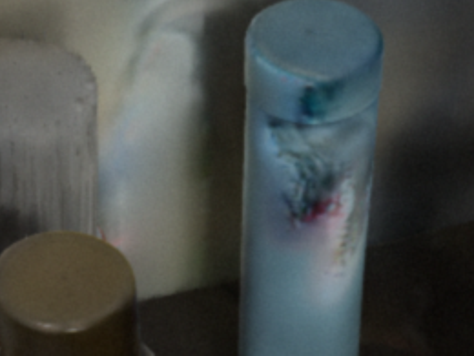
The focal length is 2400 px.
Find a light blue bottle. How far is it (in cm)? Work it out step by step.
Position in the image: (294, 190)
Edges: (242, 223), (367, 227)
Apparent span = √((367 − 242)² + (227 − 223)²) = 125 px
Physical span ≈ 4.1 cm
Distance = focal length × physical span ÷ apparent span = 2400 × 4.1 ÷ 125 = 78.7 cm
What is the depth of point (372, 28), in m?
0.77
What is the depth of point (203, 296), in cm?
88.9
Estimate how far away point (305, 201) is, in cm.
76.8
